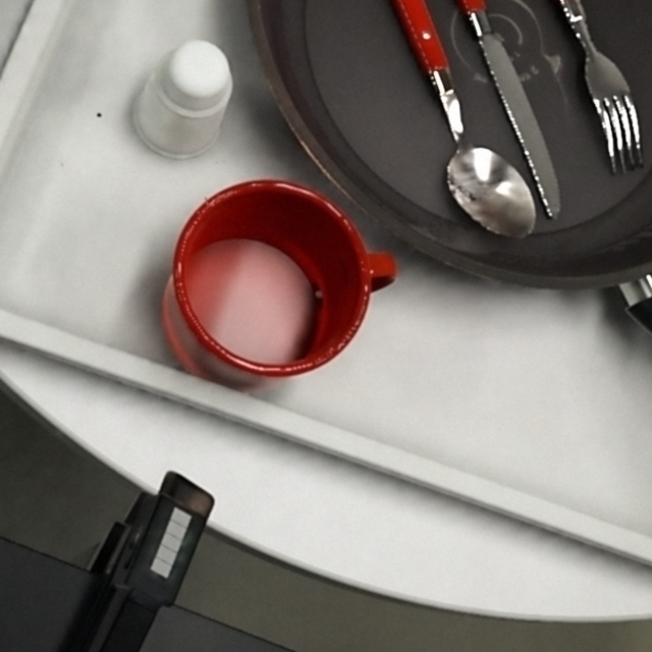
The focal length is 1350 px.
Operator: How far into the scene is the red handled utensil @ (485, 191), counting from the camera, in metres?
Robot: 0.723
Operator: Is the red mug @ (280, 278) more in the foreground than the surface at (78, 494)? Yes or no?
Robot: yes
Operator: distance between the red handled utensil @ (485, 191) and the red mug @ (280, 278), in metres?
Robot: 0.124
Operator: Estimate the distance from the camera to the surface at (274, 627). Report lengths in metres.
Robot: 1.388
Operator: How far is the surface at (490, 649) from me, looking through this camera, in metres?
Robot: 1.440
